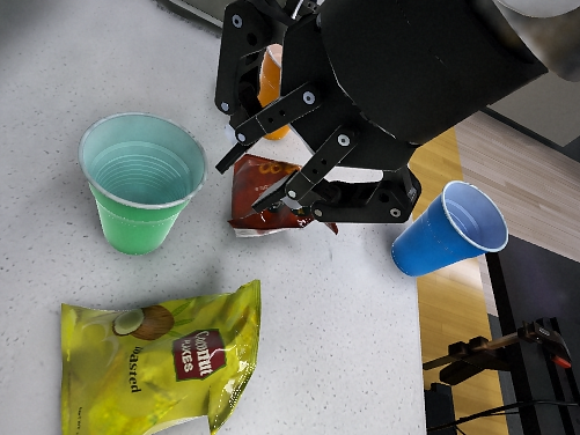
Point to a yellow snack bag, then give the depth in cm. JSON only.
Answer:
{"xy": [188, 365], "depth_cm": 26.6}

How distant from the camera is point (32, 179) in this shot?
1.185 feet

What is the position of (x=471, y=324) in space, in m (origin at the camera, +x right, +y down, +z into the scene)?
(0.815, 0.480, 1.682)

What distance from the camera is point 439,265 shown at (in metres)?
0.453

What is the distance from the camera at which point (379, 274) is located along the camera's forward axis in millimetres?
475

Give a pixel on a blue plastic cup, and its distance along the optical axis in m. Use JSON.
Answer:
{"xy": [459, 216], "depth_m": 0.475}

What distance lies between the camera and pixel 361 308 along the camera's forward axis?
1.439 feet

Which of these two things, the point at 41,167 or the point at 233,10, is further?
the point at 41,167

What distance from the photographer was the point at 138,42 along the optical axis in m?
0.514

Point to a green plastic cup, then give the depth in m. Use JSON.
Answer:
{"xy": [131, 183], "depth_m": 0.360}

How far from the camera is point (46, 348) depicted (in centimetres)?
29.8

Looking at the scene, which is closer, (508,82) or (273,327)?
(508,82)

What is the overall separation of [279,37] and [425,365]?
0.626 m

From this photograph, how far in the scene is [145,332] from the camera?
11.53 inches

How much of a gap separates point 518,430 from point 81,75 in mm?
1859

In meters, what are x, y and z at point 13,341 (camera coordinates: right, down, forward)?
(-0.215, 0.097, 0.291)

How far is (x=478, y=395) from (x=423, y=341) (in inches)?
11.73

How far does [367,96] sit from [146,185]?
0.942 feet

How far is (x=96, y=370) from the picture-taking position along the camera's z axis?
276 mm

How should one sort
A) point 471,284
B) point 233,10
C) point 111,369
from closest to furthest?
point 233,10 < point 111,369 < point 471,284
